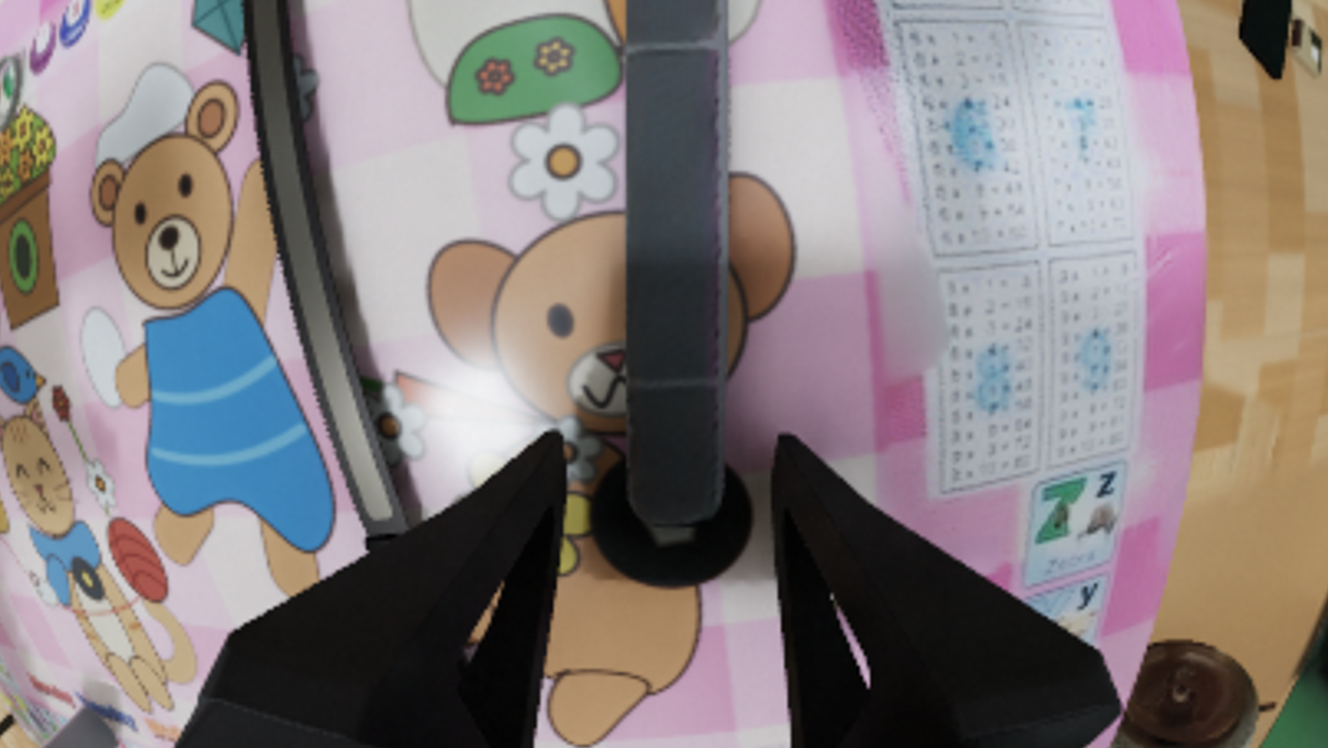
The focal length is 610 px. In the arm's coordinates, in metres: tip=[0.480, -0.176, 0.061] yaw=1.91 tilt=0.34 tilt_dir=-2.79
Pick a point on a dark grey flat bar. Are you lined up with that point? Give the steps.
Dark grey flat bar: at (677, 41)
Going straight down, the gripper lands at: (670, 448)
Gap right in the image ≈ -0.001 m
Gap up in the image ≈ 0.080 m
Image right, in the arm's axes = (cos(yaw), sin(yaw)) = (cos(1.91), sin(1.91)) = (-0.333, 0.943)
Image up, in the arm's axes = (-sin(yaw), cos(yaw)) = (-0.943, -0.333)
Move = gap right × image right + gap up × image up = -0.001 × (-0.333, 0.943) + 0.080 × (-0.943, -0.333) = (-0.075, -0.028) m
New position = tip + move = (0.480, -0.176) + (-0.075, -0.028) = (0.405, -0.204) m
Length of the move = √((-0.075)² + (-0.028)²) = 0.080 m
Lined up (within 0.02 m)? 0.080 ≥ 0.02, so no
